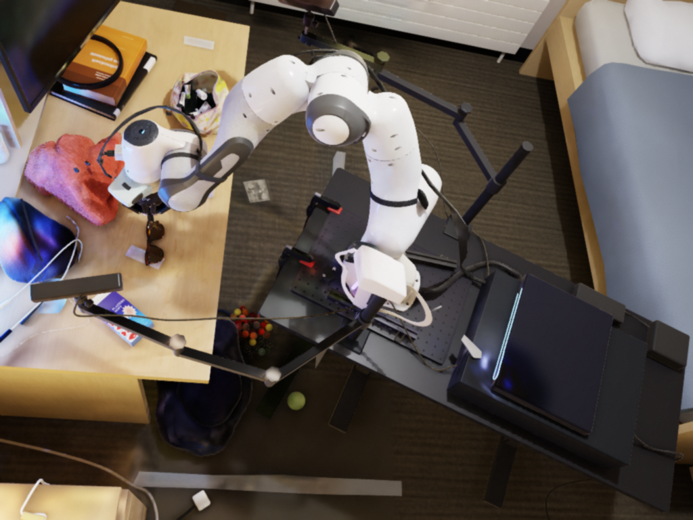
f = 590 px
If I drew a straight line from the spot at <675, 232> to the sunglasses at <151, 258>, how long would it be? Roughly is fine.
=> 182 cm
Give the depth of the spot at <461, 252> relative to the camera. Roughly is fine.
=> 154 cm
Does the spot at <4, 470> appear deeper in the image than the sunglasses at <151, 258>? Write 1 for yes and 0 for no.
=> 1
Looking at this photo, is the spot at <155, 460> farther from the camera than the black book at <55, 90>? Write 1 for yes and 0 for no.
=> 1
Camera-to-laptop at <549, 347> range? Roughly is fine.
=> 155 cm
